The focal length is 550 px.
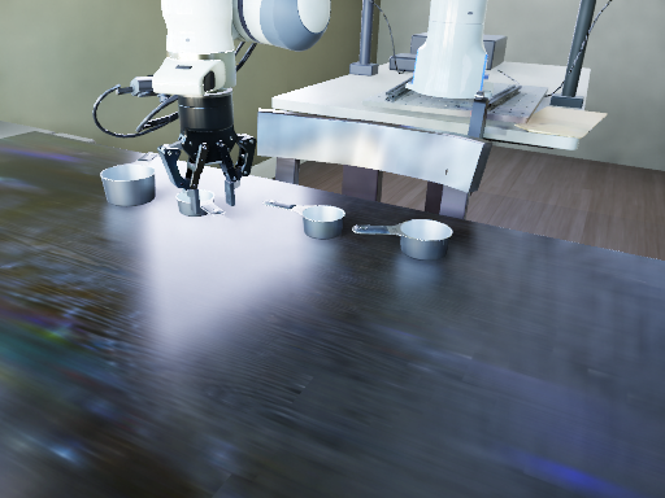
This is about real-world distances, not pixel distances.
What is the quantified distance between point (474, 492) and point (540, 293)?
1.116ft

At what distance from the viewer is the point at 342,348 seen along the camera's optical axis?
22.50 inches

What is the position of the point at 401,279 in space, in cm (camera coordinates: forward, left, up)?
(71.0, -8.9, -3.9)

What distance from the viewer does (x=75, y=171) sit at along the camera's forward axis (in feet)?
3.437

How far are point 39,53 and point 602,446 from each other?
205.9 centimetres

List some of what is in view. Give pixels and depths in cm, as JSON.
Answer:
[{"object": "silver container", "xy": [330, 218], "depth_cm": 85.2}, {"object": "largest metal cup", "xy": [140, 186], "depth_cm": 88.9}, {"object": "chair", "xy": [416, 151], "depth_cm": 97.4}, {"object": "flat tan sheet", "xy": [573, 118], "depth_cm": 112.5}]

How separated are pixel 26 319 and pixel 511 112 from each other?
90.4 centimetres

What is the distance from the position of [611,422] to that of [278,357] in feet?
1.016

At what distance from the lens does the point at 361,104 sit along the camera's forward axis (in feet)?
3.946

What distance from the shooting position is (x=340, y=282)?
698 mm

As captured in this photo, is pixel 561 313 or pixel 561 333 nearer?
pixel 561 333

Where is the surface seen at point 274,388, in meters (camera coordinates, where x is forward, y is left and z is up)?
(0.511, 0.053, -0.129)

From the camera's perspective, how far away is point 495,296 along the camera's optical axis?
0.680 metres

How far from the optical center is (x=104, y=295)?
0.649 m

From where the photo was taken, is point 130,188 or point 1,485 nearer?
point 1,485

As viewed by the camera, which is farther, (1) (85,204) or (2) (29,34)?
(2) (29,34)

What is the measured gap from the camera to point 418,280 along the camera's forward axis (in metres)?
0.709

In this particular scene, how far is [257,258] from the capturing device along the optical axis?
2.455 feet
